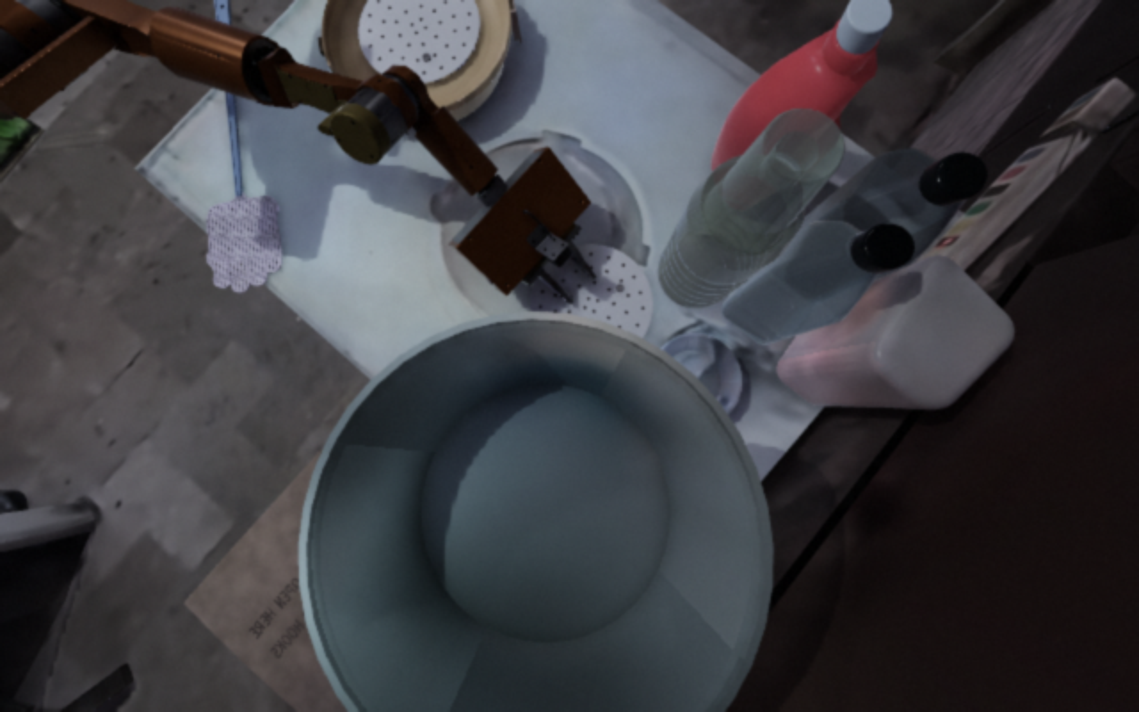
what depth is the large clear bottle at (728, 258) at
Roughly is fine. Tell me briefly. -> Roughly 40 cm.
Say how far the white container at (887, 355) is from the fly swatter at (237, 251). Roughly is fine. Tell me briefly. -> Close to 81 cm.
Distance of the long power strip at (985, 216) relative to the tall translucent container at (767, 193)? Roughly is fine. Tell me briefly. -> Roughly 43 cm.
